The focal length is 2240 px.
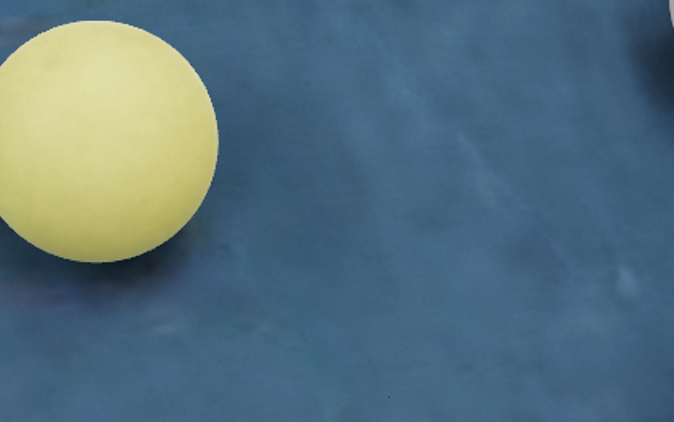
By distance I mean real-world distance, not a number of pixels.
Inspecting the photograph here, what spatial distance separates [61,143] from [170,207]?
33 mm

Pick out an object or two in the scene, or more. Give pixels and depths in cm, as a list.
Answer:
- yellow ball (118, 149): 55.4 cm

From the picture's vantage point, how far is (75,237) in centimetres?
56.5

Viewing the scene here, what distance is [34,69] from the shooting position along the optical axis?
56.1 cm

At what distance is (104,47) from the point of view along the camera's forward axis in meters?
0.563

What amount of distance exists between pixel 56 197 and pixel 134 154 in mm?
22

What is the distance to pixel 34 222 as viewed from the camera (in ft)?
1.854

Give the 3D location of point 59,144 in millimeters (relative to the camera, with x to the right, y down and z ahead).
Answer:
(-68, -16, 553)

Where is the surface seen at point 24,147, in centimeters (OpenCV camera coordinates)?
(-7.7, -1.6, 55.6)

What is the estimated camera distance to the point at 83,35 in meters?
0.567

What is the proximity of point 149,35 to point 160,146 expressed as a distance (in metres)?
0.034

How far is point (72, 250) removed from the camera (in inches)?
22.45

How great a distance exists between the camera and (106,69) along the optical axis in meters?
0.558

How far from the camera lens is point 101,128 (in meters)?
0.553
